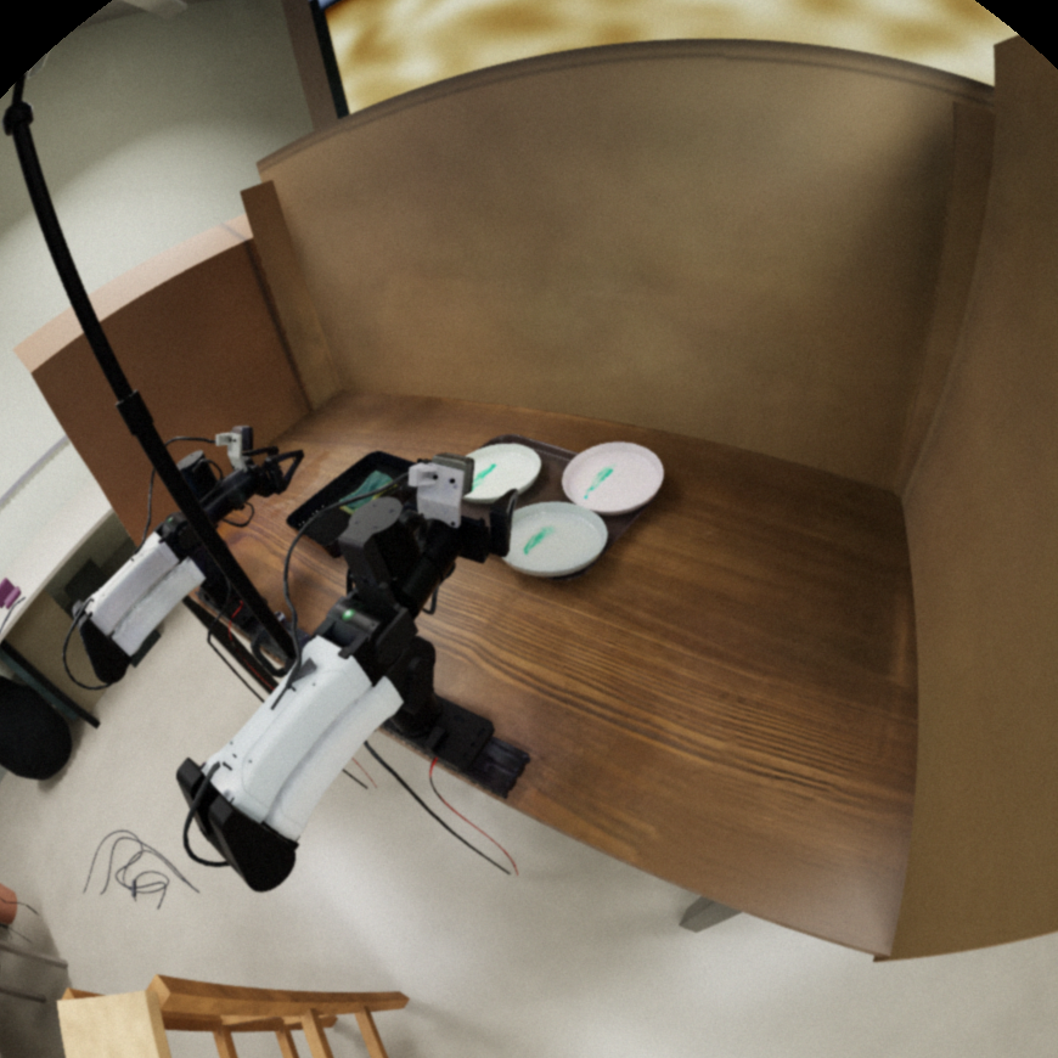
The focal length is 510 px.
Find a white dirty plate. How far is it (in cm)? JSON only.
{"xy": [612, 482], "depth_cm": 91.0}
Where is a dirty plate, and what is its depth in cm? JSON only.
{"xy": [567, 534], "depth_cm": 84.4}
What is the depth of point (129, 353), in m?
0.848
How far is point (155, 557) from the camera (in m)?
0.656
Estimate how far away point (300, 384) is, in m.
1.344
